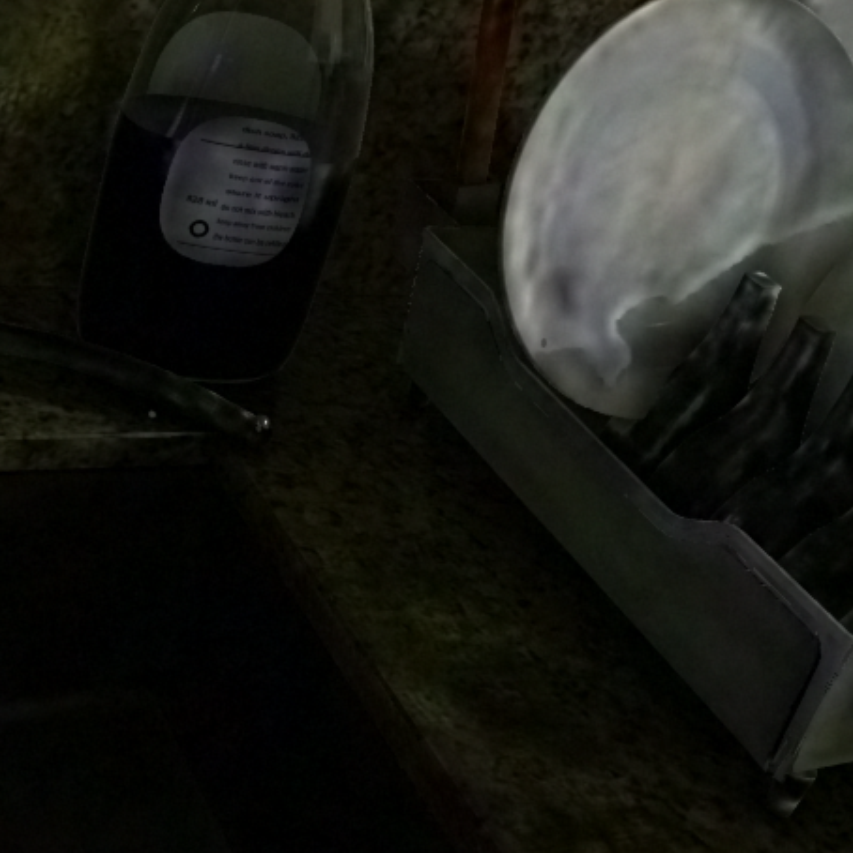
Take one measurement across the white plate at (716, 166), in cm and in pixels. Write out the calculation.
True size ≈ 19.9 cm
Edge pixels: (550, 383), (810, 9)
Size in the image = √((810 − 550)² + (383 − 9)²) = 455 px
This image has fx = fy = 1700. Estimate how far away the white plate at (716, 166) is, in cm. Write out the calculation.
Depth = focal length × true size / size in the image = 1700 × 19.9 / 455 = 74.4 cm
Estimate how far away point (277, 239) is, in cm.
76.7
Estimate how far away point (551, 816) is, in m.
0.598
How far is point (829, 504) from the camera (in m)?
0.716
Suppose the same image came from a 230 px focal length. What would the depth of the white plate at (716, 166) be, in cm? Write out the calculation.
Depth = focal length × true size / size in the image = 230 × 19.9 / 455 = 10.1 cm
